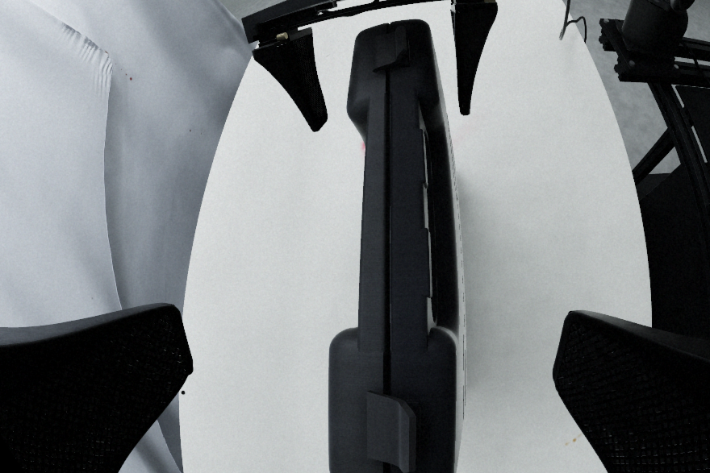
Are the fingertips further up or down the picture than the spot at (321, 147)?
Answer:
down
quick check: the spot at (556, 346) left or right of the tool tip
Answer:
right
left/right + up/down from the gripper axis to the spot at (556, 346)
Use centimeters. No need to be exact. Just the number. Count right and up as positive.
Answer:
18, -13
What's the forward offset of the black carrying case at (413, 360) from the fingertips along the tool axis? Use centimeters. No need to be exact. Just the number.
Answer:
4
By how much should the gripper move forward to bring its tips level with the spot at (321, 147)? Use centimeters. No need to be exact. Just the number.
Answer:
38
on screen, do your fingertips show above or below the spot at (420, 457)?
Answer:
above
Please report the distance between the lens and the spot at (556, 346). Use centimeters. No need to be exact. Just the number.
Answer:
27
